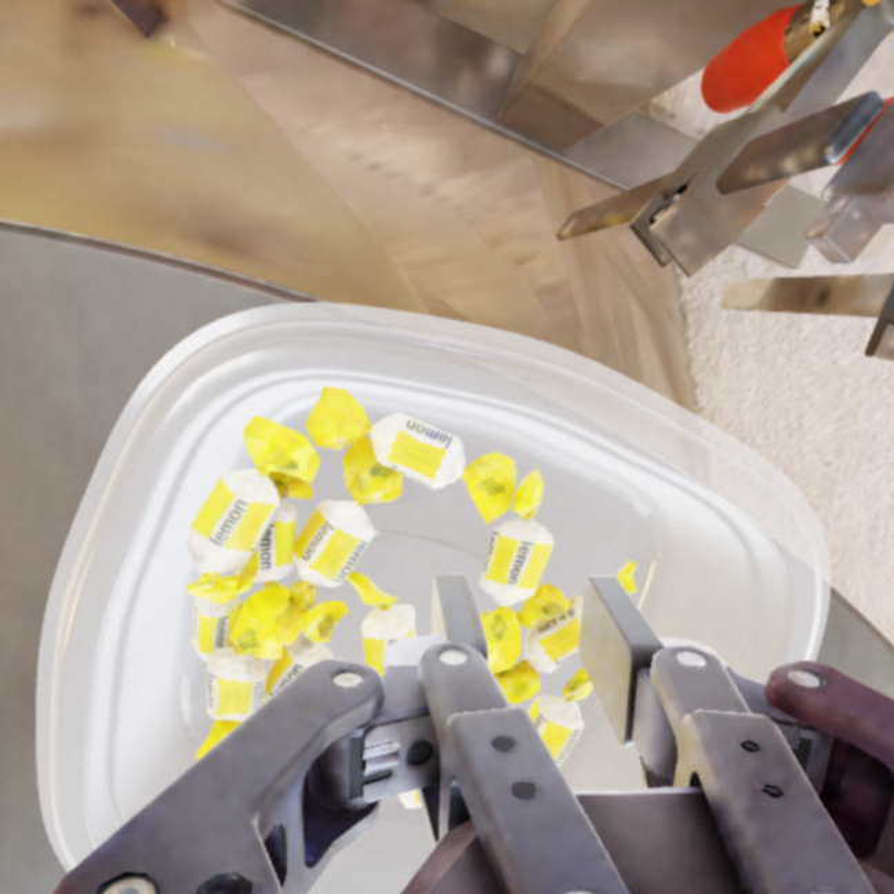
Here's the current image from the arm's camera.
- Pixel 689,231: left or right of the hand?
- right
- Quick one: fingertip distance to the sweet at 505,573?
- around 1.1 inches
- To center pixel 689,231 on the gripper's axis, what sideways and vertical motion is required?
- right 2.7 inches / up 3.5 inches
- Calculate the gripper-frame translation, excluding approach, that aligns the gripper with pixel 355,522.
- left 1.6 inches / up 0.5 inches
